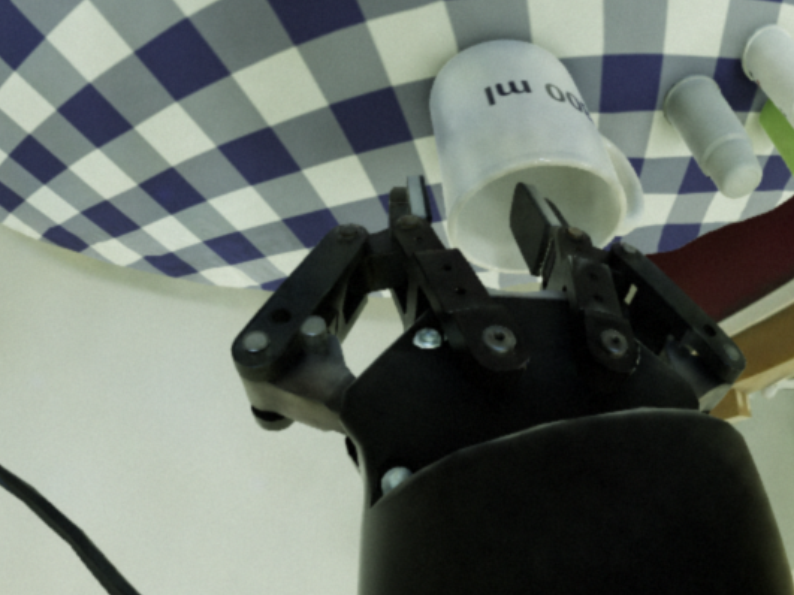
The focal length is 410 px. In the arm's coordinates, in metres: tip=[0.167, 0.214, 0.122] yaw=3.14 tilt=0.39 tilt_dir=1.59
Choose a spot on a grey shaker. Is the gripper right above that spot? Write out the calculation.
Grey shaker: at (693, 102)
Going straight down, the gripper lands at: (448, 88)
Offset right in the picture: about 0.141 m
Offset up in the picture: about 0.031 m, ignoring height (the point only appears below the landing spot because of the viewpoint)
Picture right, in the arm's axes = (cos(yaw), sin(yaw)) = (cos(3.14), sin(3.14)) = (-1.000, 0.002)
Picture up, in the arm's axes = (-sin(yaw), cos(yaw)) = (-0.002, -1.000)
Move = offset right * picture right + offset up * picture up = 0.141 * (-1.000, 0.002) + 0.031 * (-0.002, -1.000) = (-0.141, -0.031) m
Target = tip + move = (0.167, 0.214) + (-0.141, -0.031) = (0.026, 0.183) m
Distance to move = sqrt((-0.141)^2 + (-0.031)^2) = 0.144 m
Lined up (within 0.02 m)? 0.144 >= 0.02, so no
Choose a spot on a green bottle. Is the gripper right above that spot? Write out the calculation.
Green bottle: at (772, 123)
Going straight down, the gripper lands at: (448, 88)
Offset right in the picture: about 0.220 m
Offset up in the picture: about 0.039 m, ignoring height (the point only appears below the landing spot because of the viewpoint)
Picture right, in the arm's axes = (cos(yaw), sin(yaw)) = (cos(3.14), sin(3.14)) = (-1.000, 0.002)
Picture up, in the arm's axes = (-sin(yaw), cos(yaw)) = (-0.002, -1.000)
Move = offset right * picture right + offset up * picture up = 0.220 * (-1.000, 0.002) + 0.039 * (-0.002, -1.000) = (-0.220, -0.039) m
Target = tip + move = (0.167, 0.214) + (-0.220, -0.039) = (-0.053, 0.175) m
Distance to move = sqrt((-0.220)^2 + (-0.039)^2) = 0.223 m
Lined up (within 0.02 m)? 0.223 >= 0.02, so no
